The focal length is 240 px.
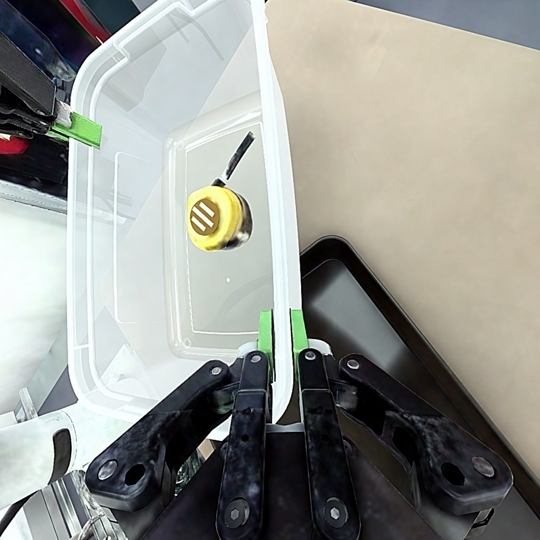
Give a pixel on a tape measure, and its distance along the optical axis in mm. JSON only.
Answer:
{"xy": [228, 211], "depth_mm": 234}

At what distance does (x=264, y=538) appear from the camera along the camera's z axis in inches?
2.46

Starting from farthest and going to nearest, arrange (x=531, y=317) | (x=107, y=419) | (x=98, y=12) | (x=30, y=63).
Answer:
(x=98, y=12) > (x=107, y=419) > (x=531, y=317) > (x=30, y=63)

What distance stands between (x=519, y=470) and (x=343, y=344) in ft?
0.54

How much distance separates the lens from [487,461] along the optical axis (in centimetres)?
7.2

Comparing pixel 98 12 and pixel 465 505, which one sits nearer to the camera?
pixel 465 505

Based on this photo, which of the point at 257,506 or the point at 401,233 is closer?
the point at 257,506

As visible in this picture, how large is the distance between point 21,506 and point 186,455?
540mm

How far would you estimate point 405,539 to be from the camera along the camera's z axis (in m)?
0.06

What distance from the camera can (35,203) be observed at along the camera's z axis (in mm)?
1383

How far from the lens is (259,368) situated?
0.11 m

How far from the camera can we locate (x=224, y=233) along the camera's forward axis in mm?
237

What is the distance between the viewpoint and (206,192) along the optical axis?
0.24 m

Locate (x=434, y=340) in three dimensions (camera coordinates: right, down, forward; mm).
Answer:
(167, 72, 248)

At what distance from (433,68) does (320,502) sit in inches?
15.23

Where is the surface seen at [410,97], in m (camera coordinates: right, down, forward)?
(0.159, -0.196, 0.276)

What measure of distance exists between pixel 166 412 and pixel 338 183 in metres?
0.29

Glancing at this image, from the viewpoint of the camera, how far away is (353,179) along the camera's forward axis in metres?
0.29
